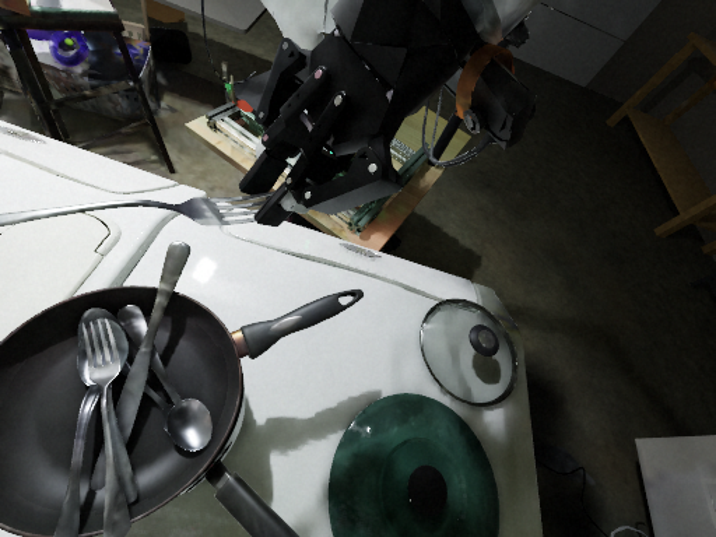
The physical width of the glass lid at (x=453, y=344) comes out to 18.8 cm.
Between the fork at (x=200, y=213) and the glass lid at (x=453, y=344), the nearer to the camera turns out to be the fork.
Of the spoon at (x=193, y=417) and the stool at (x=52, y=119), the more distant from the viewpoint is the stool.
